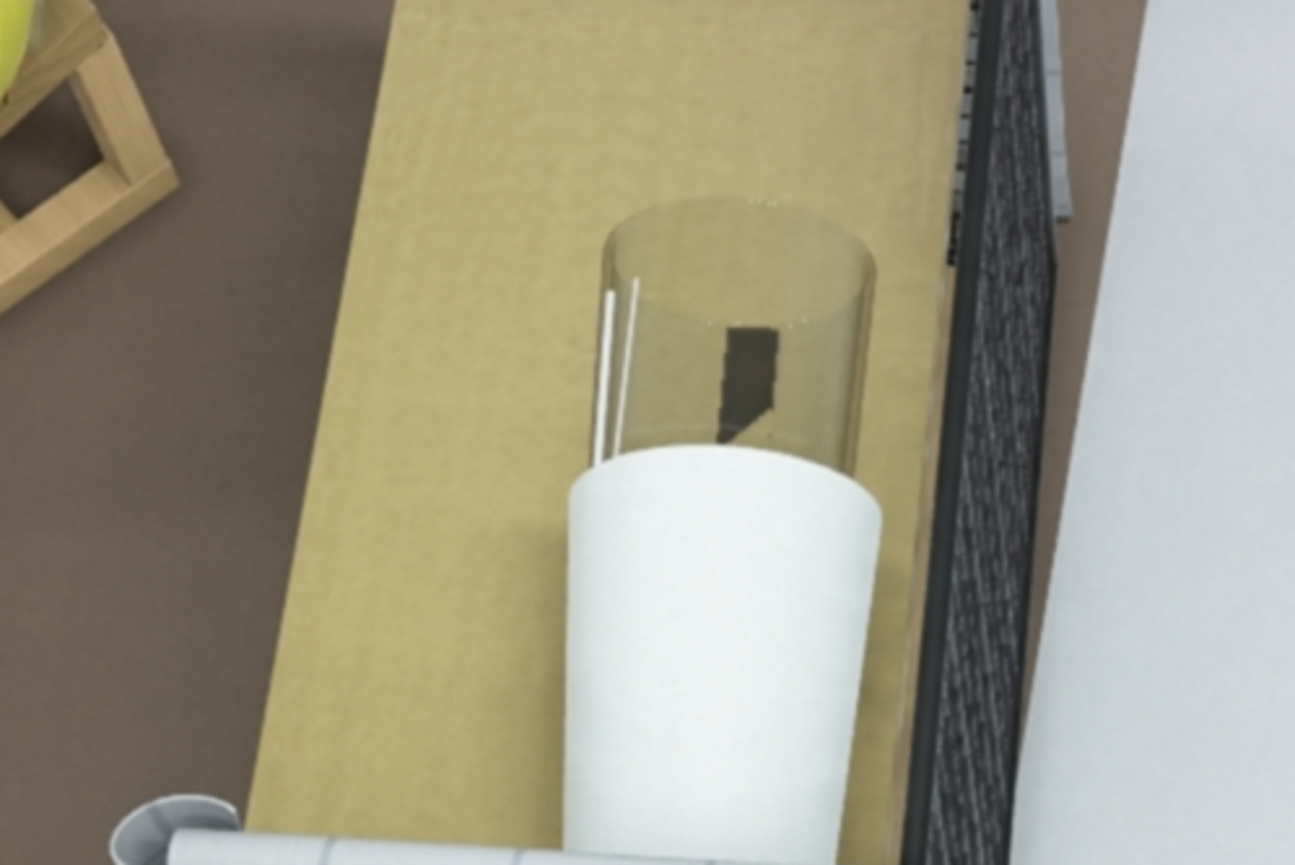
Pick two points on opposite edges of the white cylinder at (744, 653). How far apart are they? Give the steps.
Real size ≈ 6.6 cm
Endpoints: (566, 643), (861, 661)
Size in pixels = √((861 − 566)² + (661 − 643)²) = 296 px
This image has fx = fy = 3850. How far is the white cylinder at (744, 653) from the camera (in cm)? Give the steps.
Distance from the camera = focal length × real size ÷ size in pixels = 3850 × 6.6 ÷ 296 = 85.8 cm
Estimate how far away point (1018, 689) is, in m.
1.054
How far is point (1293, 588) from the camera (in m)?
1.069
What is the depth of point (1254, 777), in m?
1.043
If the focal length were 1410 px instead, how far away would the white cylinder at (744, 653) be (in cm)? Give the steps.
Distance from the camera = focal length × real size ÷ size in pixels = 1410 × 6.6 ÷ 296 = 31.4 cm
